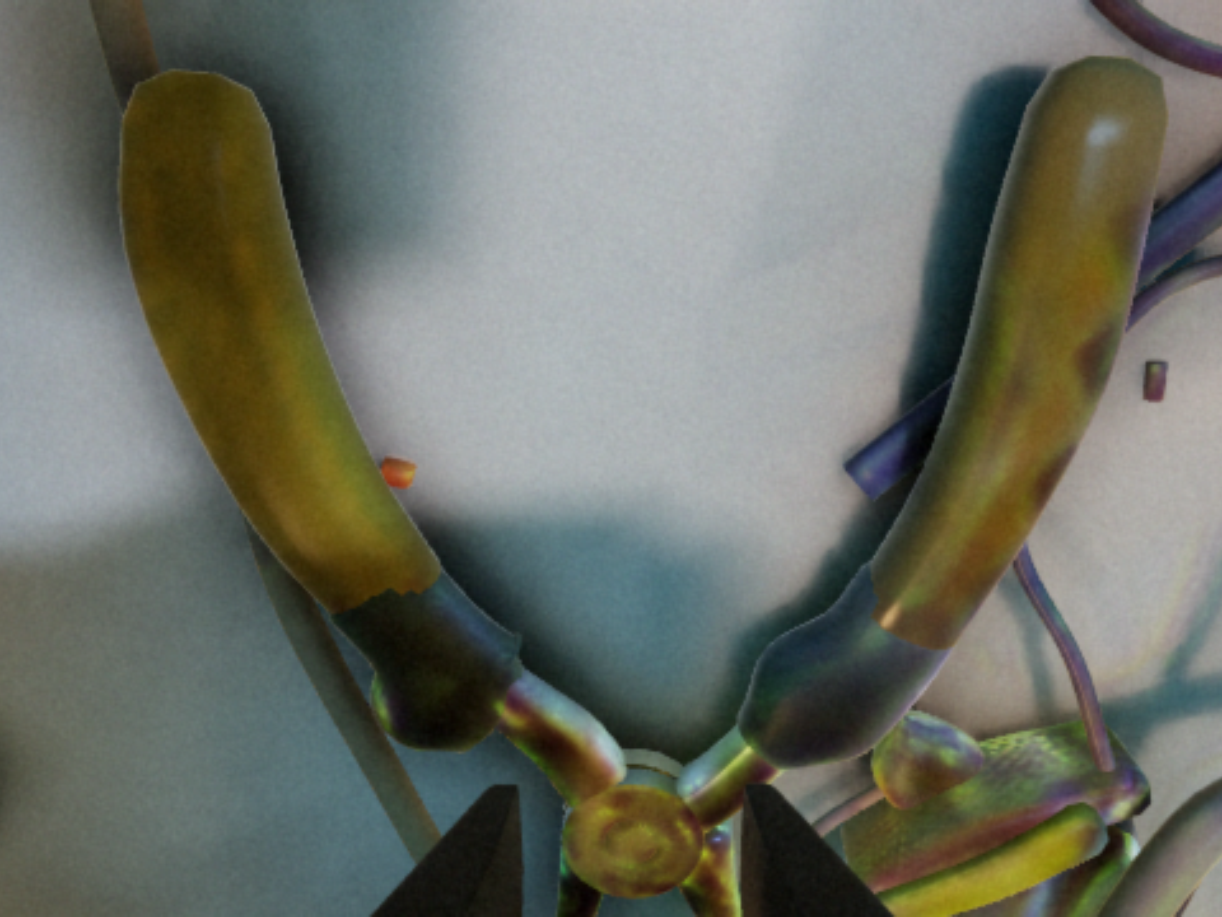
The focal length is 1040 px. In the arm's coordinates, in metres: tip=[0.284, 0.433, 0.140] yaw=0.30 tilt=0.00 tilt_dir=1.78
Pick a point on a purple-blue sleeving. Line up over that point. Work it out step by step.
Purple-blue sleeving: pixel (1202, 220)
Spot straight below the gripper: (630, 628)
Offset right in the image ≈ 0.068 m
Offset up in the image ≈ 0.057 m
Image right, in the arm's axes = (cos(yaw), sin(yaw)) = (cos(0.30), sin(0.30)) = (0.955, 0.296)
Image up, in the arm's axes = (-sin(yaw), cos(yaw)) = (-0.296, 0.955)
Move = offset right · image right + offset up · image up = 0.068 · (0.955, 0.296) + 0.057 · (-0.296, 0.955) = (0.048, 0.075) m
New position = tip + move = (0.284, 0.433) + (0.048, 0.075) = (0.332, 0.508) m
Distance to move = √(0.048² + 0.075²) = 0.089 m
Lined up already (within 0.02 m)? 0.089 ≥ 0.02, so no
